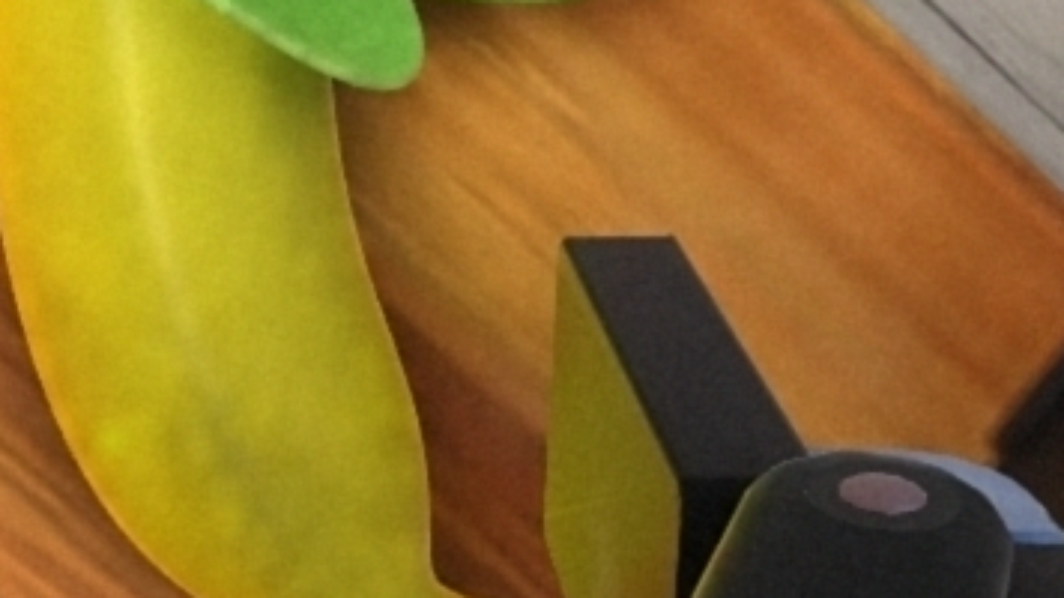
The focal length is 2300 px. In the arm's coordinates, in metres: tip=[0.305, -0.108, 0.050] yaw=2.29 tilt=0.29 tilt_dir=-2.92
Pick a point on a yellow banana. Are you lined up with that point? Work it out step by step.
Yellow banana: pixel (180, 348)
Going straight down, the gripper lands at: (57, 313)
Error right in the picture ≈ 0.009 m
Error up in the picture ≈ -0.002 m
Picture right, in the arm's axes = (cos(yaw), sin(yaw)) = (cos(2.29), sin(2.29)) = (-0.659, 0.752)
Picture up, in the arm's axes = (-sin(yaw), cos(yaw)) = (-0.752, -0.659)
Move = error right × picture right + error up × picture up = 0.009 × (-0.659, 0.752) + (-0.002) × (-0.752, -0.659) = (-0.004, 0.008) m
Target = tip + move = (0.305, -0.108) + (-0.004, 0.008) = (0.301, -0.100) m
Distance to move = √((-0.004)² + 0.008²) = 0.009 m
Lined up (within 0.02 m)? 0.009 < 0.02, so yes
